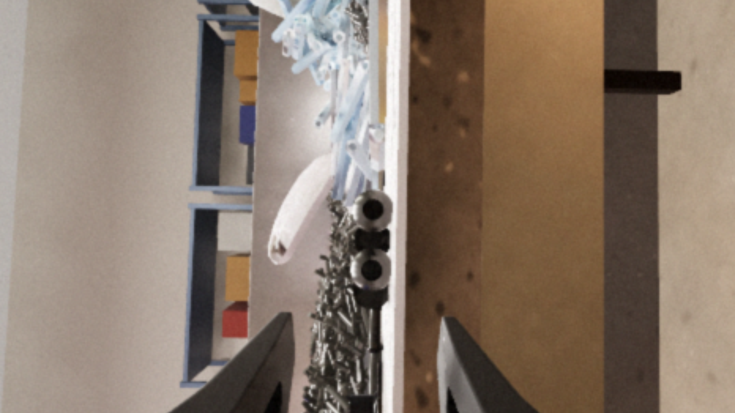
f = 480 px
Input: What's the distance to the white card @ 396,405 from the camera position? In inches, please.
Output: 4.6 inches.
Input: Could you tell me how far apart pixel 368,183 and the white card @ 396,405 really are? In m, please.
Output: 0.617 meters.
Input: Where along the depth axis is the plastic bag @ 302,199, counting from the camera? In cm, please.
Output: 90.9 centimeters.
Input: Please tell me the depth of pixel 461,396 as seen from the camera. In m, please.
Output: 0.084 meters.
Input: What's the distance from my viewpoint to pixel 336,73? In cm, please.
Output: 80.9 centimeters.
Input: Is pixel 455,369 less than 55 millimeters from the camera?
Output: No.
